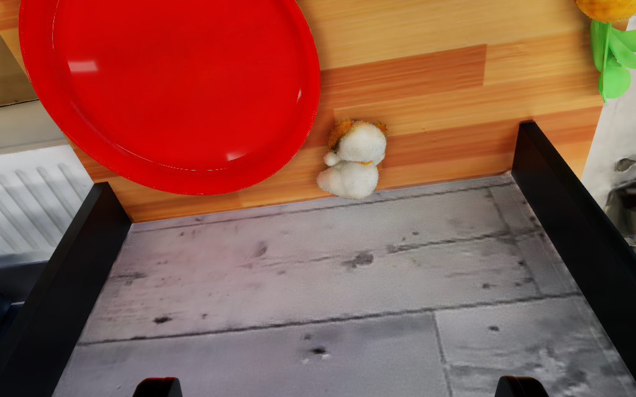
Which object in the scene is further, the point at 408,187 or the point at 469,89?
the point at 408,187

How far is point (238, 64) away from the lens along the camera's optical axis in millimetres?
273

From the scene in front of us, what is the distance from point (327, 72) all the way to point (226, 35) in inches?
2.75

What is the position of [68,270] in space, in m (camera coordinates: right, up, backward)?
(-0.168, -0.048, -0.280)

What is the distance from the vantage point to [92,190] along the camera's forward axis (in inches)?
13.06

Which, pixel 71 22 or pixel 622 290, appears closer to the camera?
pixel 622 290

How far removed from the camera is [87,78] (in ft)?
0.92

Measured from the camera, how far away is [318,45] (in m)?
0.27

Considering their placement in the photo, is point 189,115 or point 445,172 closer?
point 189,115

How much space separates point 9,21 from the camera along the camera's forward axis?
258 millimetres

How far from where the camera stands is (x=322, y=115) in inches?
11.96

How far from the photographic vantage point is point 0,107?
0.40 m

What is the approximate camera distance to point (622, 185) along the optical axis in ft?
3.60

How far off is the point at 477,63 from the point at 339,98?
96 mm

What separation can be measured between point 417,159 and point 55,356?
28.4cm

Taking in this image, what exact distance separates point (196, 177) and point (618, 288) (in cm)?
28.3

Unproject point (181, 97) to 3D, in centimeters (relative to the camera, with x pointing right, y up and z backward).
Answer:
(-9.4, 7.0, -28.7)
